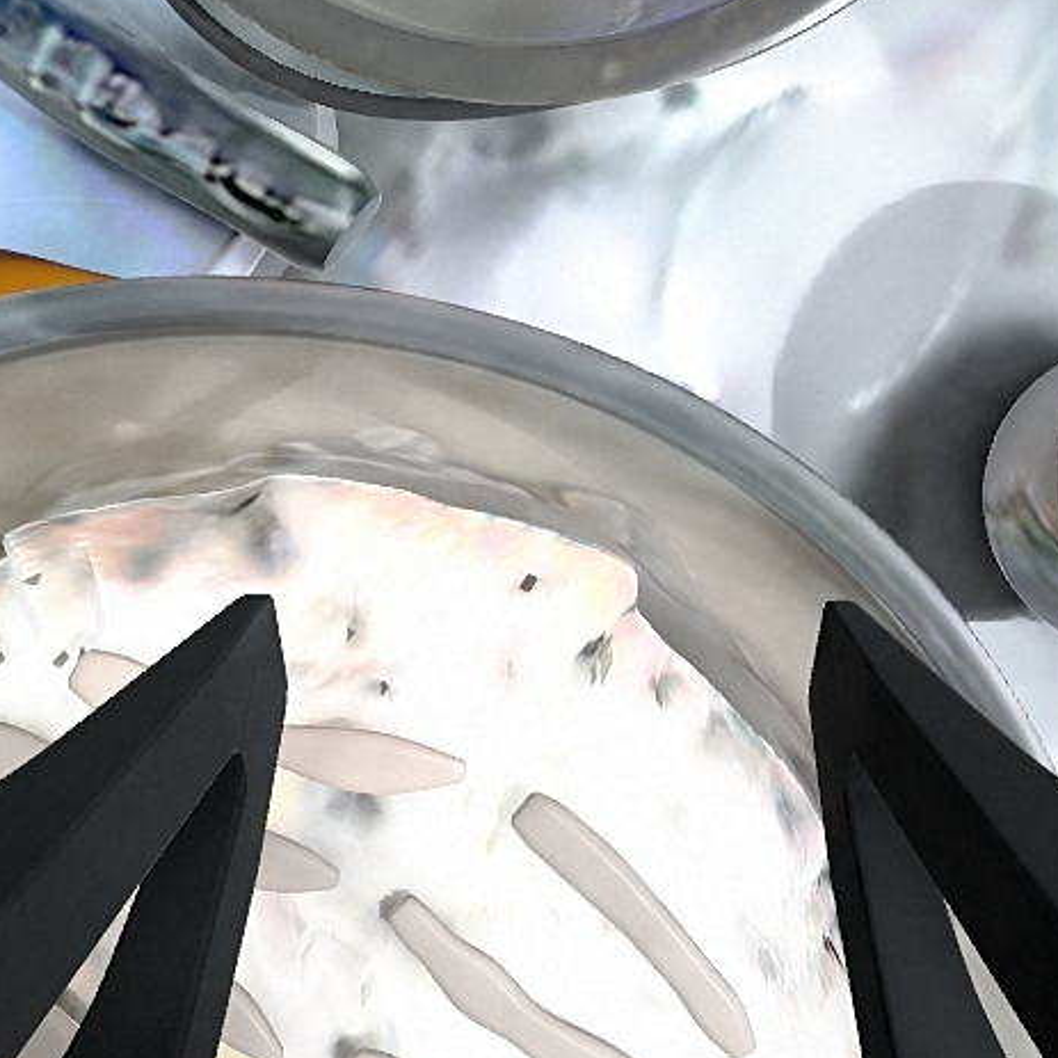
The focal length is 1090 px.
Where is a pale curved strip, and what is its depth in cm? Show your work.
Pixel: (574, 858)
Opposite edges: (525, 799), (758, 1046)
Apparent span = √((758 − 525)² + (1046 − 799)²) = 340 px
True span ≈ 8.3 cm
Distance = focal length × true span / apparent span = 1090 × 8.3 / 340 = 26.6 cm
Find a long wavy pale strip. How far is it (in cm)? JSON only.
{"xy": [467, 988], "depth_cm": 25.5}
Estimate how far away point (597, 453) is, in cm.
23.5
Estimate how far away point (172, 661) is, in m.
0.09
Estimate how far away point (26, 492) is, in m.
0.26
